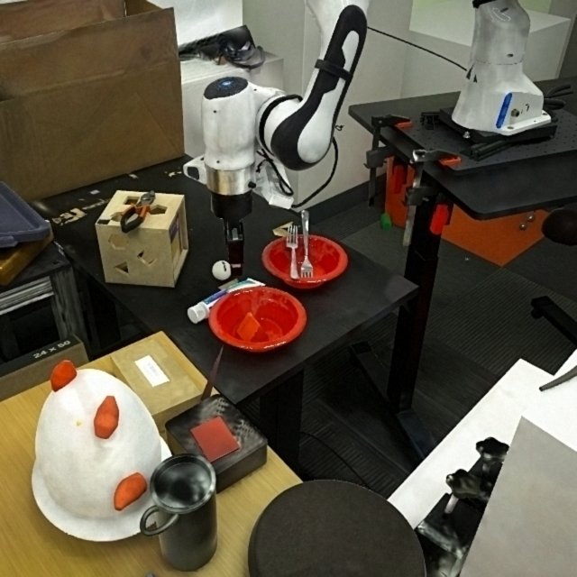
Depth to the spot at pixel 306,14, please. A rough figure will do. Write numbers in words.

two hundred twenty-nine centimetres

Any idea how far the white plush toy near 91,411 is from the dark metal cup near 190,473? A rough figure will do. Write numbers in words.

fourteen centimetres

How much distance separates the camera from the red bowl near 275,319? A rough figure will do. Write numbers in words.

one hundred eighteen centimetres

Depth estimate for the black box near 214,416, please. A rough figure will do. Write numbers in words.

ninety centimetres

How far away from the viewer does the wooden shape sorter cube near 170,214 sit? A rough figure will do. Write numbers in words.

one hundred twenty-three centimetres

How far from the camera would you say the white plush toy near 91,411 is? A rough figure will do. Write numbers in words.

seventy centimetres

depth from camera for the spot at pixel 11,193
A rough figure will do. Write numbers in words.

one hundred thirty-two centimetres

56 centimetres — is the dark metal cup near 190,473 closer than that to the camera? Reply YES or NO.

NO

